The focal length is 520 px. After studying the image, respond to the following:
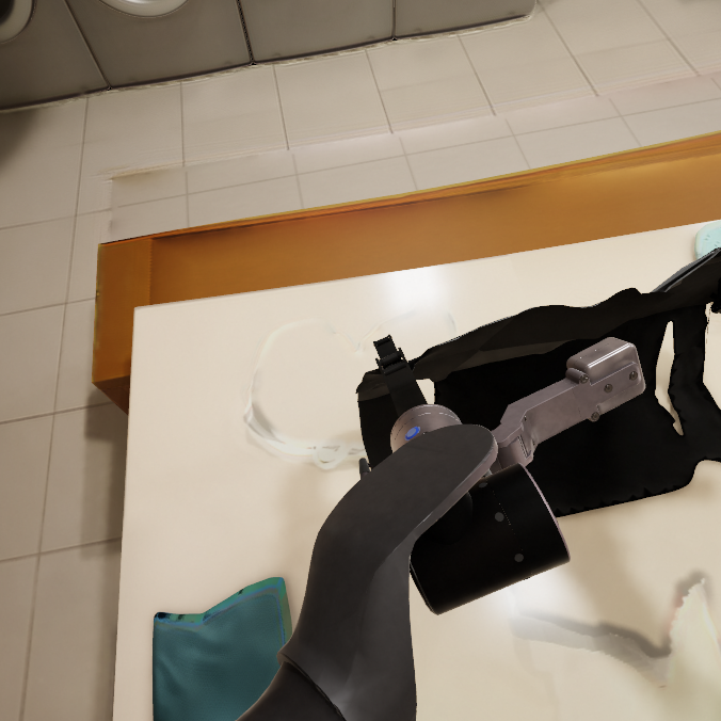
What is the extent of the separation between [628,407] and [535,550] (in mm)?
676

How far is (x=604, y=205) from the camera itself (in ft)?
4.509

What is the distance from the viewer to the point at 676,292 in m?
0.725

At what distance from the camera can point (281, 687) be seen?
0.707 feet

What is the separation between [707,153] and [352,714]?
170.6 cm

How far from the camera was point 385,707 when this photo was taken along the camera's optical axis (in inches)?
8.03

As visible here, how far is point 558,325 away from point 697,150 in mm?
1264

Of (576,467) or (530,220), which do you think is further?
(530,220)

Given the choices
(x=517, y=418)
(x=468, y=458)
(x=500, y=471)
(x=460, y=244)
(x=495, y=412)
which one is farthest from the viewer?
(x=460, y=244)

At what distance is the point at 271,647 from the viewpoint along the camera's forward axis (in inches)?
27.06

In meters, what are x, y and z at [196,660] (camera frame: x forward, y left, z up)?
(0.683, 0.218, -0.401)

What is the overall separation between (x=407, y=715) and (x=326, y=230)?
127.5 cm

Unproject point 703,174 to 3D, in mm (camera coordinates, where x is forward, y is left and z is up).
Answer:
(1408, -899, 488)

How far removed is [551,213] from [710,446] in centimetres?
75.6

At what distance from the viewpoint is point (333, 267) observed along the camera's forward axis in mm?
1323

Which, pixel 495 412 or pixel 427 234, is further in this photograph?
pixel 427 234

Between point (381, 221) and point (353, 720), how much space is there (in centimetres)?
129.5

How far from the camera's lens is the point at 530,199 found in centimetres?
139.7

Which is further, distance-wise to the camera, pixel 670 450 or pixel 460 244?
pixel 460 244

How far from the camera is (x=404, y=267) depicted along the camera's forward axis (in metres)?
1.311

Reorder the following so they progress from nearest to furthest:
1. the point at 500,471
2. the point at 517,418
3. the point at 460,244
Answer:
the point at 500,471 → the point at 517,418 → the point at 460,244

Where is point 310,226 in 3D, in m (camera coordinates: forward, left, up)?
(1.394, 0.132, 0.355)

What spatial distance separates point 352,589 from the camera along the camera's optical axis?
219mm
